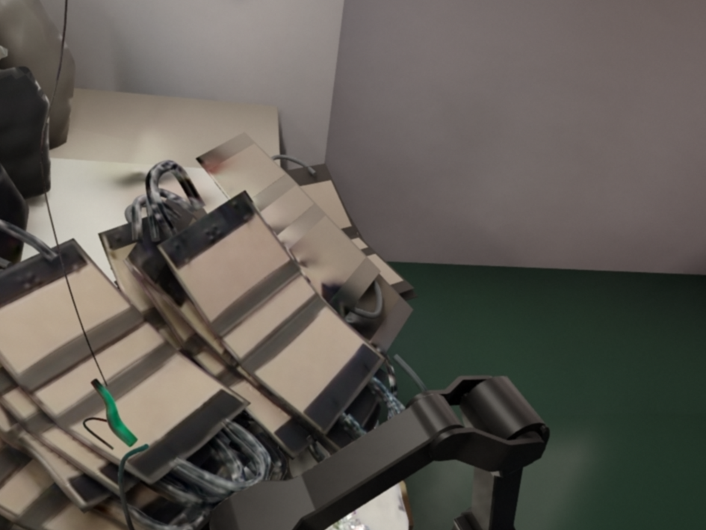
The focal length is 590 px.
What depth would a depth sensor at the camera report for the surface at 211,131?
Around 1.91 metres
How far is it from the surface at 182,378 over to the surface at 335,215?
Around 0.65 metres
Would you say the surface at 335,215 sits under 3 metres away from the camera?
Yes
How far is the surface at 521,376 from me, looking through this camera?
Around 2.20 metres
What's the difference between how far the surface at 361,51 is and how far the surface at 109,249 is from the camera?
Around 1.21 metres
